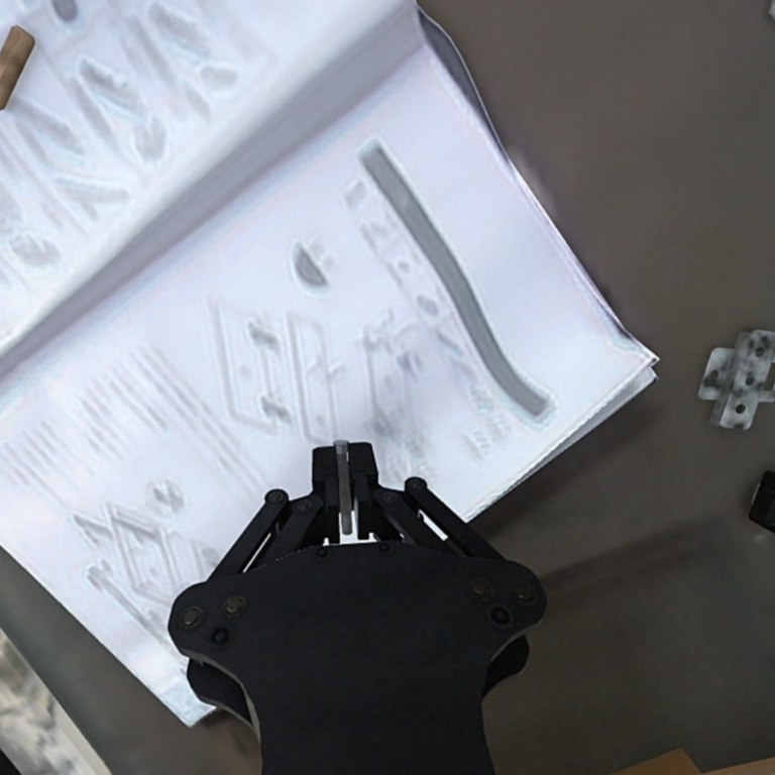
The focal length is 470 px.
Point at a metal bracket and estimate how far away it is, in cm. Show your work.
Location: (745, 364)
Edges: (726, 427), (759, 330)
Size in pixels = sqrt((759 - 726)^2 + (427 - 330)^2) = 102 px
Real size ≈ 4.8 cm
Depth = focal length * real size / size in pixels = 470 * 4.8 / 102 = 22.1 cm
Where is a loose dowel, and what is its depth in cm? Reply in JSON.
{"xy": [19, 54], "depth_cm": 17.3}
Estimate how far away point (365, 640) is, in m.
0.104
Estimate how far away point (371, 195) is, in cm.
19.6
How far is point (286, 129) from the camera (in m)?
0.189
